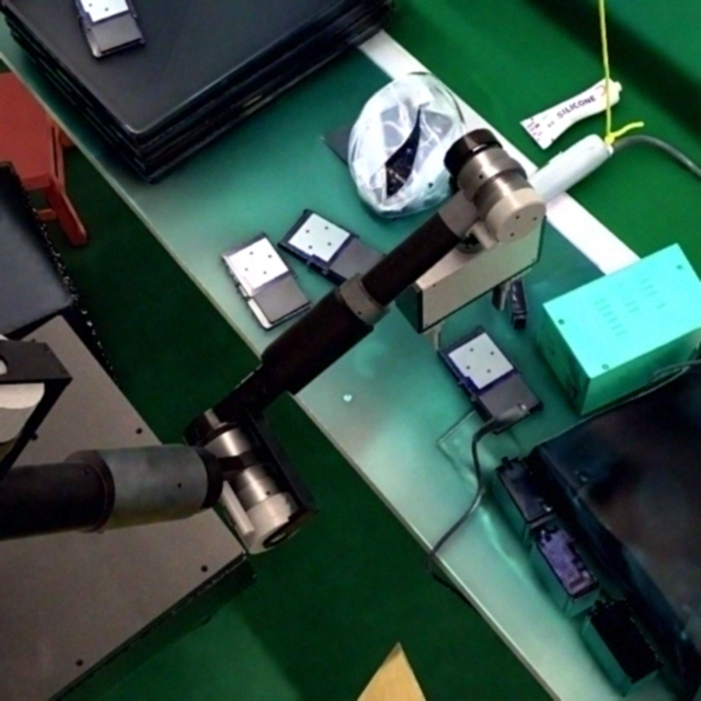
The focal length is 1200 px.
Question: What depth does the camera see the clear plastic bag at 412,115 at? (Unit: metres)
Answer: Roughly 1.45 metres.

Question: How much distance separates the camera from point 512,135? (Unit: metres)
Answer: Roughly 1.52 metres.

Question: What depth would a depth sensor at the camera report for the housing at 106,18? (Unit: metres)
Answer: Roughly 1.50 metres.

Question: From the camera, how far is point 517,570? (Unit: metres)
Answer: Roughly 1.25 metres.

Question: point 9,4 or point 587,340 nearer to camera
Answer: Point 587,340.

